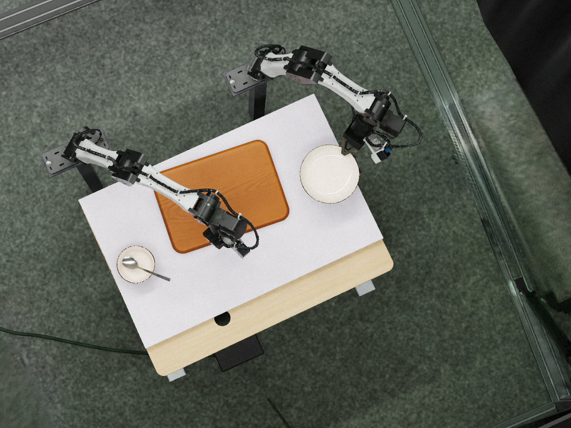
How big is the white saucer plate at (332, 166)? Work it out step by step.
Actual span ≈ 17.9 cm
Edges: (299, 174), (359, 174)
Apparent span = 359 - 299 = 60 px
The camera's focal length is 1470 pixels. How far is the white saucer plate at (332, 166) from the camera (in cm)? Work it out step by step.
Distance = focal length × actual span / apparent span = 1470 × 17.9 / 60 = 438.5 cm
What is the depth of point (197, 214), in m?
4.163
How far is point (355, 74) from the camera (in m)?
5.228
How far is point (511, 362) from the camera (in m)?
5.081
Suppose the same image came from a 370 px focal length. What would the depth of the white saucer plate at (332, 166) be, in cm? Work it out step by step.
Distance = focal length × actual span / apparent span = 370 × 17.9 / 60 = 110.4 cm
